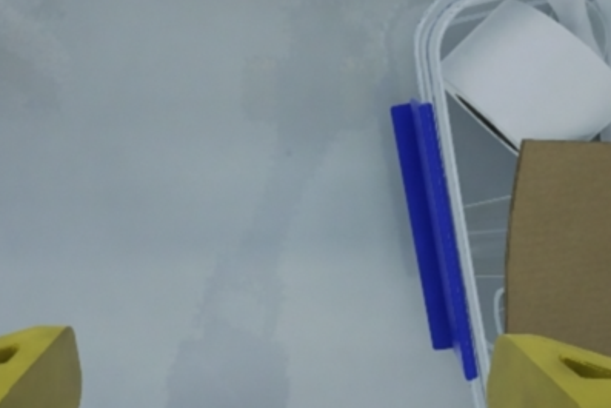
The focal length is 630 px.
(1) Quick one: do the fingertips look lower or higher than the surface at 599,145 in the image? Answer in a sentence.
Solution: The fingertips are lower in the image.
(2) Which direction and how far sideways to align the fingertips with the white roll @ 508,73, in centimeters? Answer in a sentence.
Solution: The left-right offset of the white roll @ 508,73 with respect to the end effector is 9.1 cm to the right.
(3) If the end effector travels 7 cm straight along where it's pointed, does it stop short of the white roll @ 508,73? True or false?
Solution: true
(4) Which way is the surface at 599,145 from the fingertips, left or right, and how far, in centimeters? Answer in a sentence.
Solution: To line the gripper up with the surface at 599,145, it needs to move 12.6 cm to the right.
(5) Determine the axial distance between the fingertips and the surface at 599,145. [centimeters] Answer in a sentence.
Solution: Counting only the direction the gripper points, the surface at 599,145 is ahead of the jaw tips by 14.9 cm.
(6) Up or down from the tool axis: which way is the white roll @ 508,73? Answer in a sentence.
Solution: For pointing at the white roll @ 508,73, the required vertical shift in the gripper's own frame is down.
